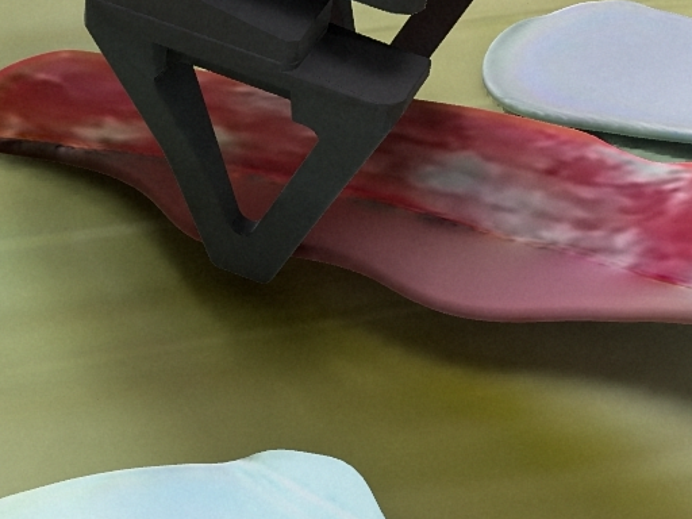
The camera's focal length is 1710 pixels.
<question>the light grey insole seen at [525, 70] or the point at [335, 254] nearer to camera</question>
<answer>the point at [335, 254]</answer>
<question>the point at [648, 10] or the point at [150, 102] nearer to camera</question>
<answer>the point at [150, 102]</answer>
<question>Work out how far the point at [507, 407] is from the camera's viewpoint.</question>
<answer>371 mm</answer>
